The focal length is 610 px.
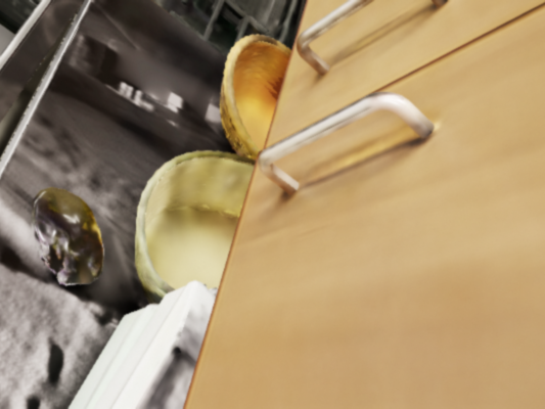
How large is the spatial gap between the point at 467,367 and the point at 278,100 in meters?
0.291

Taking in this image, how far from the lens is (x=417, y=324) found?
24.8 cm

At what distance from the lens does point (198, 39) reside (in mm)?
703

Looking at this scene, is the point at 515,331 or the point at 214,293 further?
the point at 214,293

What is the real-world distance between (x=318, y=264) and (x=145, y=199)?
0.774 feet

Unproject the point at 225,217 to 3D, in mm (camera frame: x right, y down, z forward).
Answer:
(-50, 14, 648)

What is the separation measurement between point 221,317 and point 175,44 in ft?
1.338

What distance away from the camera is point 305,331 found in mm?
297

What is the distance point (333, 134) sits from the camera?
0.375 meters

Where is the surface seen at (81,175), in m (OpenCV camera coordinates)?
(-0.175, -0.027, 0.550)

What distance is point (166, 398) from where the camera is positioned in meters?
0.392

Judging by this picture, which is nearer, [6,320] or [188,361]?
[188,361]

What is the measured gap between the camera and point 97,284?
53.0 centimetres

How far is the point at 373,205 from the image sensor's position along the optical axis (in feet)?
1.015

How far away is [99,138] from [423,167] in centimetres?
36.9

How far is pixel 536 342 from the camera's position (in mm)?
207

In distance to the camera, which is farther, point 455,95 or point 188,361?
point 188,361

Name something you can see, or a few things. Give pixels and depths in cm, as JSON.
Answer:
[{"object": "white box", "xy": [165, 310], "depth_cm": 46.4}]
